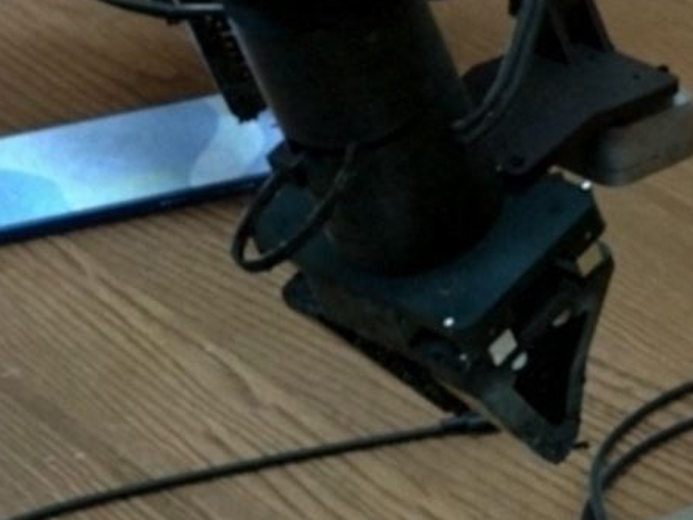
I'd like to know the distance between the surface at <548, 232> and the black charging cable located at <589, 508>. Give it in m. Digits only.
0.2
Please tell me the depth of the surface at <439, 349> as seen from the camera. Give it in m. Digits only.
1.5
Estimate the distance from the camera to the surface at <416, 27>. Give it in m. Digits only.
1.4
How far away does the black charging cable located at <589, 508> sit from the point where this was shot? Give it in m. Digits only.
1.7
distance from camera to the surface at <548, 232>? Give it in m. Digits only.
1.5
The surface at <517, 321> or the surface at <187, 484>, farther from camera?
surface at <187, 484>
please estimate depth for the surface at <463, 63>
Give it in m. Digits only.
2.0
